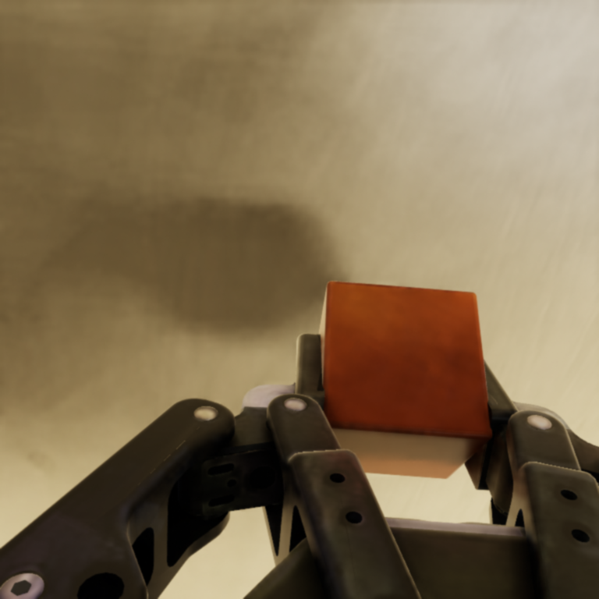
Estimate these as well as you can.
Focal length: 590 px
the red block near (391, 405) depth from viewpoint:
14 centimetres
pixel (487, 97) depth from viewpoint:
19 centimetres
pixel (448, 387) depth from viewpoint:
14 centimetres
